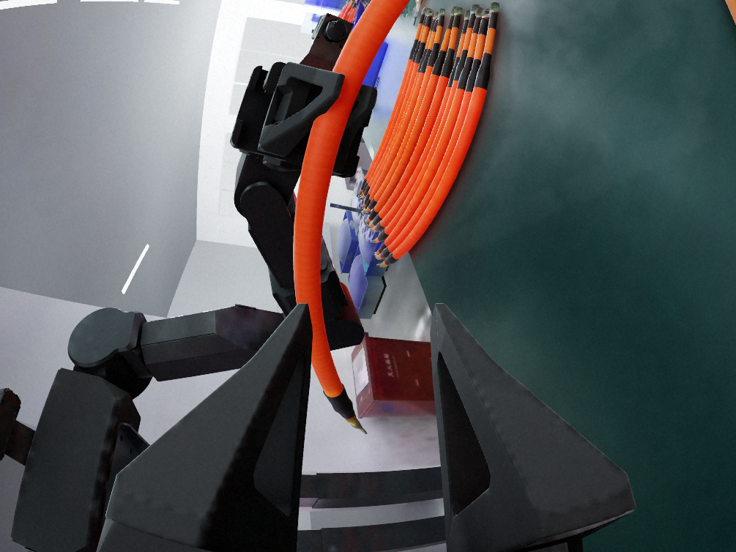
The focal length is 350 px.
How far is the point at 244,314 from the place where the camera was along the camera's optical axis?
1.708 ft

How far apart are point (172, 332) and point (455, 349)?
0.48m

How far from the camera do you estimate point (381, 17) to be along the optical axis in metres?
0.15

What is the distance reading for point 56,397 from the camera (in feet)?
1.05

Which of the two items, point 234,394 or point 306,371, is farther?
point 306,371

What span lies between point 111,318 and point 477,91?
64.1 cm

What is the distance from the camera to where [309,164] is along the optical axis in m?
0.19

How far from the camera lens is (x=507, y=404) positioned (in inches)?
2.37

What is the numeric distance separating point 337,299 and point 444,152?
29.1 centimetres

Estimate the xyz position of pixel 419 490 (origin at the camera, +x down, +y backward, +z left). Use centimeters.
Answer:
(36.5, -51.8, -8.8)

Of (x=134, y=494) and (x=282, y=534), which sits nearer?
(x=134, y=494)

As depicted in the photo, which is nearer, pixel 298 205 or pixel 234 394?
pixel 234 394

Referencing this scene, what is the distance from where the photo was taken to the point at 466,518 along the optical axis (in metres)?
0.07

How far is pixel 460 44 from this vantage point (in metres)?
0.49

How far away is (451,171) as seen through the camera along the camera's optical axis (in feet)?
1.63

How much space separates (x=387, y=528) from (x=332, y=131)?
54.9 cm

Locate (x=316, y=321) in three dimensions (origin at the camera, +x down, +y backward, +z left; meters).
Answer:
(0.033, -0.258, 0.038)
